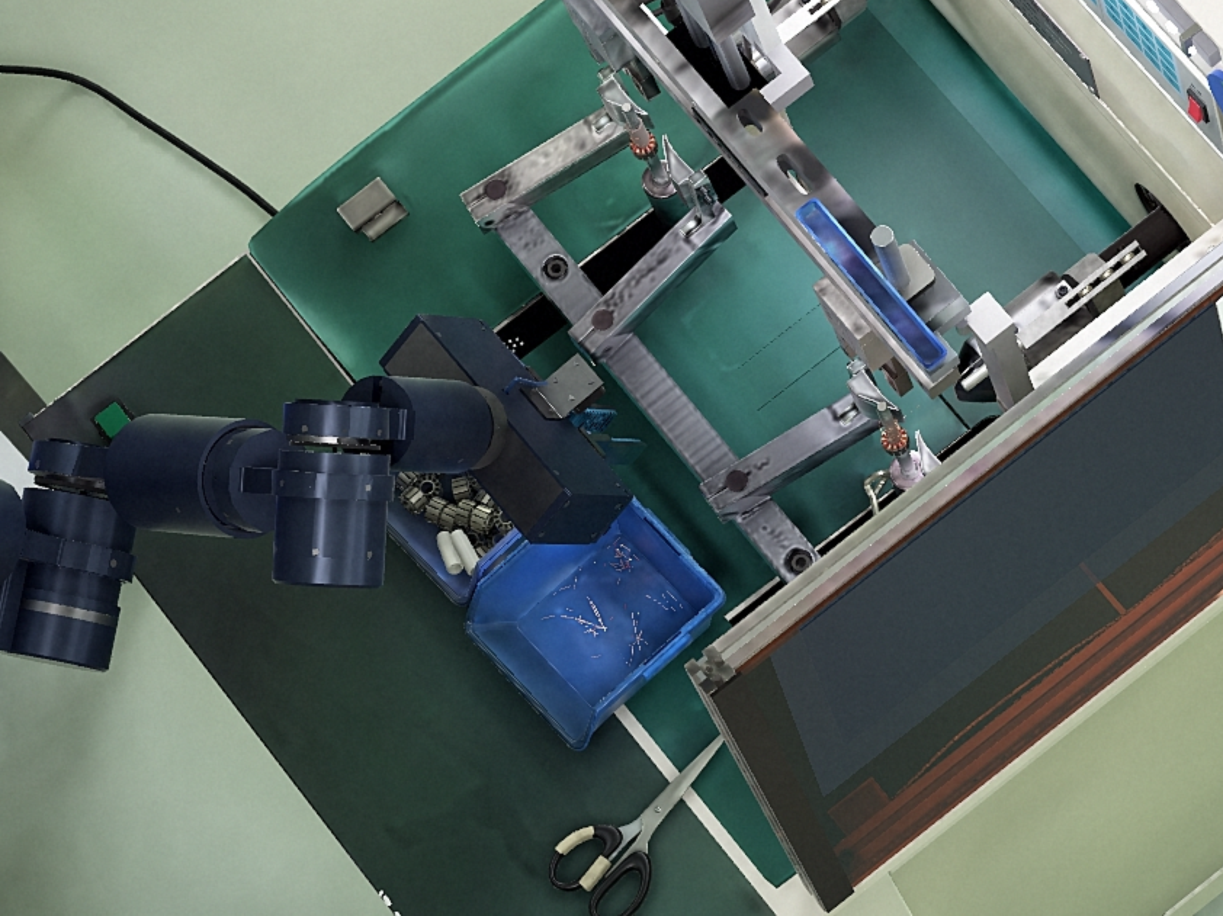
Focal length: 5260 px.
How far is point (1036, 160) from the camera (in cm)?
349.3
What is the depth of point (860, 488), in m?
3.44
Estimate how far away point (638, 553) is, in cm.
344.8
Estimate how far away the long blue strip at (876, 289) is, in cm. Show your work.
True size ≈ 12.4 cm
Opposite edges: (803, 204), (939, 363)
Apparent size = √((939 − 803)² + (363 − 204)²) = 209 px
Depth = focal length × true size ÷ apparent size = 5260 × 12.4 ÷ 209 = 312.1 cm
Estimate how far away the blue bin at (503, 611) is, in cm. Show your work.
True size ≈ 14.5 cm
Opposite edges: (511, 684), (673, 534)
Apparent size = √((673 − 511)² + (684 − 534)²) = 221 px
Depth = focal length × true size ÷ apparent size = 5260 × 14.5 ÷ 221 = 345.1 cm
